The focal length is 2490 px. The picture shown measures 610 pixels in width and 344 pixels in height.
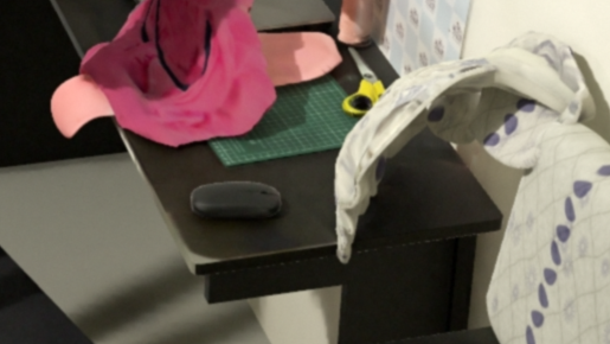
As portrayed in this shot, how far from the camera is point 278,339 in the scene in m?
4.049

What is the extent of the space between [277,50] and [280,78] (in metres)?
0.054

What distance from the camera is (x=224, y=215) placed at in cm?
301.5

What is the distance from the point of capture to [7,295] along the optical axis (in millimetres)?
3727

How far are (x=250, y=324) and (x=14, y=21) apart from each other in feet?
2.329

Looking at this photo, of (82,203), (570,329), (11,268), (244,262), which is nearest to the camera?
(570,329)

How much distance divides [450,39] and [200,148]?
1.141 feet

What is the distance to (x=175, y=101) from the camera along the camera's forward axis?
3222 millimetres

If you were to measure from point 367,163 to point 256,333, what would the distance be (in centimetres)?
132.1

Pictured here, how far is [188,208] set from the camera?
3039 mm

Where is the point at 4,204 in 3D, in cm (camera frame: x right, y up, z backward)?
(-53.4, -5.8, -442.0)

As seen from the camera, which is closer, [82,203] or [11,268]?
[11,268]

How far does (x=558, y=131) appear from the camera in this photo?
2731 mm

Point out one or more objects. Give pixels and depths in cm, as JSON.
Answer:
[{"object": "black computer mouse", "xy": [257, 202], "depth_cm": 301.8}, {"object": "yellow handled scissors", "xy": [367, 84], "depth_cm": 330.1}, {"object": "pink garment", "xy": [191, 44], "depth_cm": 325.4}]

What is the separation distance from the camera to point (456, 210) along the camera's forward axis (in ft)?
10.062

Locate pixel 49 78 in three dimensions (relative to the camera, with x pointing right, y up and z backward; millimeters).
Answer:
(-459, 167, -4466)

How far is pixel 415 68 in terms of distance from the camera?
3302mm
